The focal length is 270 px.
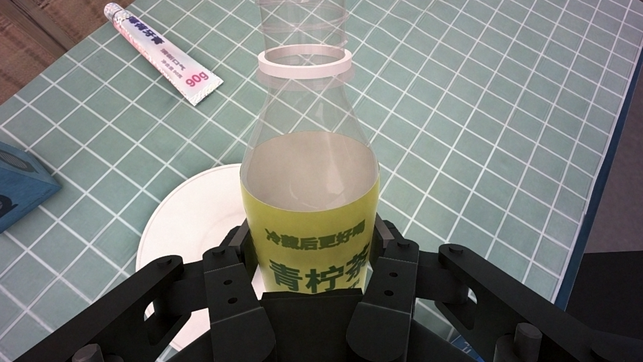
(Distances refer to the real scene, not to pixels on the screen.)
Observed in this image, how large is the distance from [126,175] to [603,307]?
0.70m

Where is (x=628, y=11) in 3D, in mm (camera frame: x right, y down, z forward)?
(529, -292, 466)

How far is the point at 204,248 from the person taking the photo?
0.30 metres

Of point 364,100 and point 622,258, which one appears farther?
point 622,258

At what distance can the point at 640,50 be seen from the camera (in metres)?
0.44

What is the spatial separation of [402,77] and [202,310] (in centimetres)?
38.8

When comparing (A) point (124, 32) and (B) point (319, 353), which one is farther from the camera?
(A) point (124, 32)

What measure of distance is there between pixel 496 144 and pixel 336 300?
14.99 inches

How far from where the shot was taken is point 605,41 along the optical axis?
0.44m

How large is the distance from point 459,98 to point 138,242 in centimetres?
45.1

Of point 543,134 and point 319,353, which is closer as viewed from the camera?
point 319,353

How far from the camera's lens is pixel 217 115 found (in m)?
0.35

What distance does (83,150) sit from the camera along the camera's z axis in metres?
0.33

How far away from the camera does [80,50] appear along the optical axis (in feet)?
1.20

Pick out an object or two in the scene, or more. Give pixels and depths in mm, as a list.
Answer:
- toothpaste tube [193,89]: 357 mm
- clear bottle [296,166]: 87 mm

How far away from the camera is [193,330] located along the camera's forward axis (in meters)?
0.27

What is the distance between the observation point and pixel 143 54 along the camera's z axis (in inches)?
14.11

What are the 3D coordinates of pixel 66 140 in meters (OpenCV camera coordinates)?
(-0.310, -0.050, 0.329)
